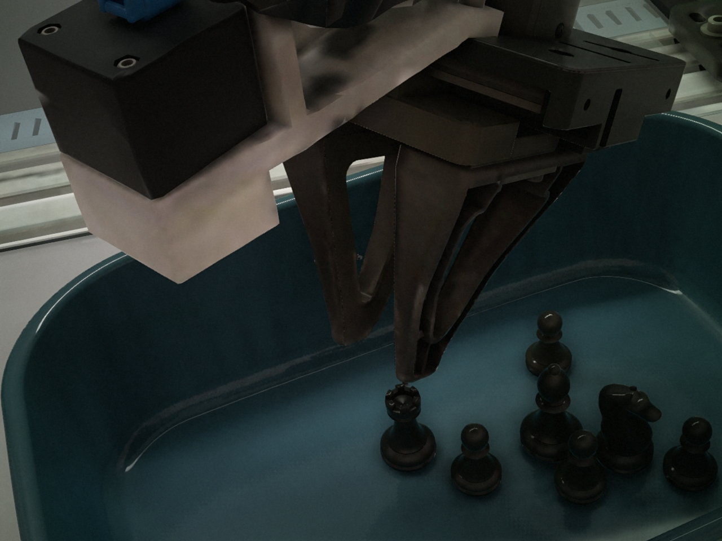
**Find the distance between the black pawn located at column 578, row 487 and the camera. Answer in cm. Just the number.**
28.7

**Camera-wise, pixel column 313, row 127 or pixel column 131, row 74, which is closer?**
pixel column 131, row 74

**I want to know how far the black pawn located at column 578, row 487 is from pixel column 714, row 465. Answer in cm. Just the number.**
4.2

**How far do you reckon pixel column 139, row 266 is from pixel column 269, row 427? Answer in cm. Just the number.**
7.1

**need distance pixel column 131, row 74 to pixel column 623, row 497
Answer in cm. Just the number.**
20.6

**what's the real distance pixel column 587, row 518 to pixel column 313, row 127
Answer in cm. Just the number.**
16.4

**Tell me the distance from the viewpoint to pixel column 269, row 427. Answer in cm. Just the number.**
32.5

